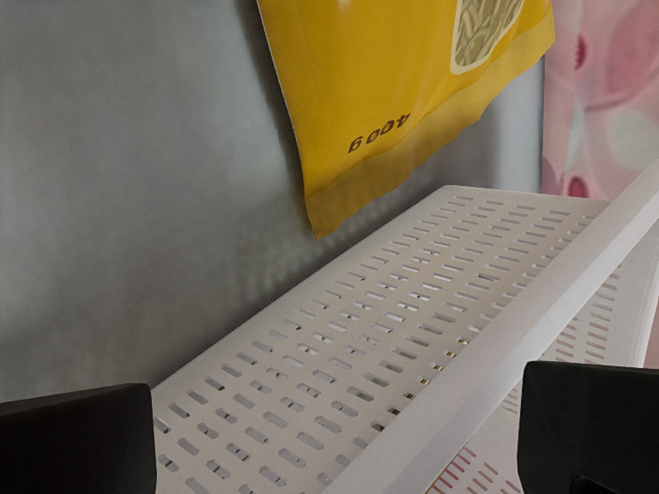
The white plastic basket located at <575, 246> appears at a camera distance of 19 centimeters.
Of the two, point <495, 419> and point <118, 349>, the one nearest the camera is point <118, 349>.
Between point <572, 109> and point <314, 121>, the greater distance from the camera belongs to point <572, 109>.
Between point <149, 394> and point <641, 154>, the nearer to the camera turns out to be point <149, 394>.
Point <214, 285> appears at a camera distance of 22 centimeters.
The direct distance between the white plastic basket located at <575, 246> and point <572, 109> works out to 20 centimeters.
